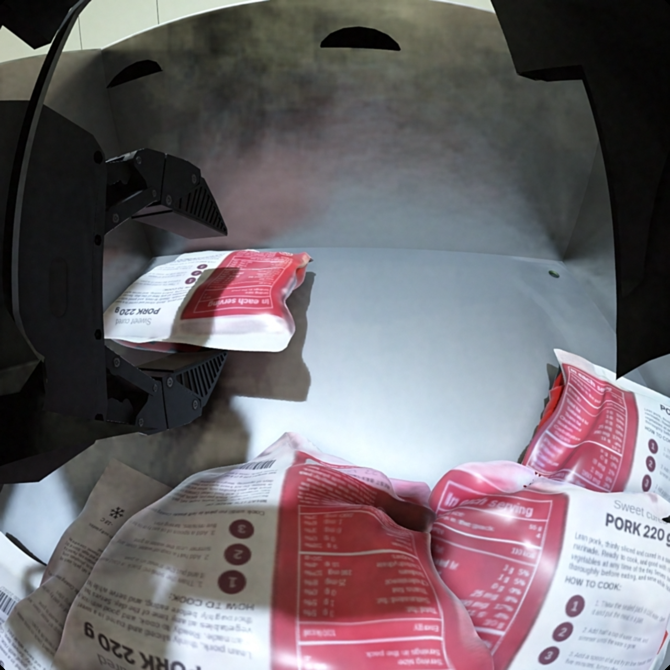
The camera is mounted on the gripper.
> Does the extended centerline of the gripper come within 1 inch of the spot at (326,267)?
Nope
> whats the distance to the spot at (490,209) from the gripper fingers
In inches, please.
9.8 inches
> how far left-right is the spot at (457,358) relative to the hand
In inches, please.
6.3 inches to the right
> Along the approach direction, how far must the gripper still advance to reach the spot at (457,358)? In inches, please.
0.2 inches
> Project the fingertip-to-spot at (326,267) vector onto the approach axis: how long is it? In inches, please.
3.3 inches
